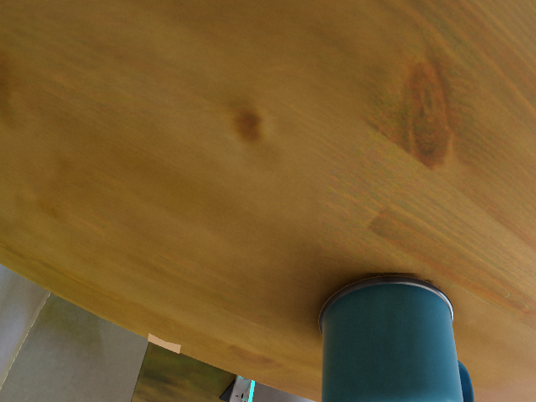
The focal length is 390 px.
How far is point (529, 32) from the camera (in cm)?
12.4
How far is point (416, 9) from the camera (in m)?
0.124
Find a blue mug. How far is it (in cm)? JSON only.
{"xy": [381, 329], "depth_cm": 19.8}
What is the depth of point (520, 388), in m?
0.325
